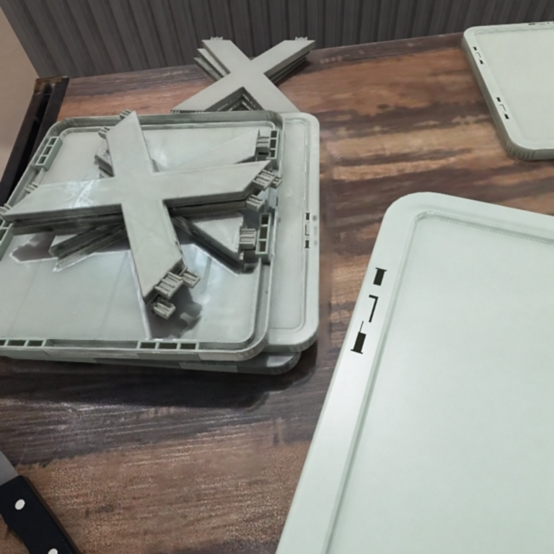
Q: Measure how far the spot at <529, 123> and the spot at <103, 146> are from each other. Answer in metres. Tell me briefly.
A: About 0.433 m, straight-line.
Q: Estimate how far from the lens the spot at <263, 103> is. Answer in metres. Tell me briefly.
A: Roughly 0.490 m from the viewpoint.
Q: Does the camera see the spot at <530, 106> at a greater distance than the spot at <103, 146>? Reply YES or NO.
A: YES
Q: Would the spot at <529, 123> be farther from the viewpoint than the spot at <532, 304>? Reply YES or NO.
A: YES
